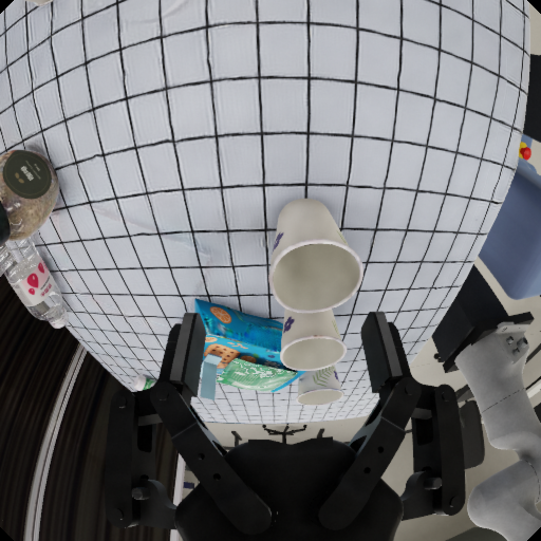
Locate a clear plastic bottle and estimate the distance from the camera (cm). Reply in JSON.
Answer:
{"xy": [16, 259], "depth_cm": 20.8}

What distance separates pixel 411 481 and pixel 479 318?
50.6 cm

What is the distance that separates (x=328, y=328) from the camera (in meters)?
0.25

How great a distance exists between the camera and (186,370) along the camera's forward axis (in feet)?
0.32

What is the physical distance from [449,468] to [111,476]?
0.424 feet

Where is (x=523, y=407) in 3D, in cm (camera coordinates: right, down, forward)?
(46.6, 25.2, 25.7)

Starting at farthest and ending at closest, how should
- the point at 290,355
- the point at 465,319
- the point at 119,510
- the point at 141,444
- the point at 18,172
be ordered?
the point at 465,319 > the point at 290,355 > the point at 18,172 > the point at 141,444 > the point at 119,510

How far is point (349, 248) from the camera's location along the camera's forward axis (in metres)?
0.17

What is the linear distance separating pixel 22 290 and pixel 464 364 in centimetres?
77.9

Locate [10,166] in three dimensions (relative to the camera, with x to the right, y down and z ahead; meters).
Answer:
(-0.240, -0.096, 0.134)

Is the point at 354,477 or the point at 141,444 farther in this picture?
the point at 141,444

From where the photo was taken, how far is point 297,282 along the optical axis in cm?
22.6

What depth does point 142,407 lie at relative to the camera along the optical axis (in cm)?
8.8

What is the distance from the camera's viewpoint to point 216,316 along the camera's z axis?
0.30m

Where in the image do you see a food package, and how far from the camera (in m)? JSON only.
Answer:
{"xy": [265, 379], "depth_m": 0.348}

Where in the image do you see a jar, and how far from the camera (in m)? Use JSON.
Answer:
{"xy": [32, 204], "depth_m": 0.158}

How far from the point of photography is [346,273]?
207 mm

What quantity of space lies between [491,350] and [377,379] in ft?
1.56

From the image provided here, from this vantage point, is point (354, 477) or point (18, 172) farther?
point (18, 172)

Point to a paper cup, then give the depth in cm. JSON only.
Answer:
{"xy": [298, 280], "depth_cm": 22.8}

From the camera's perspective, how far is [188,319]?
4.57 inches
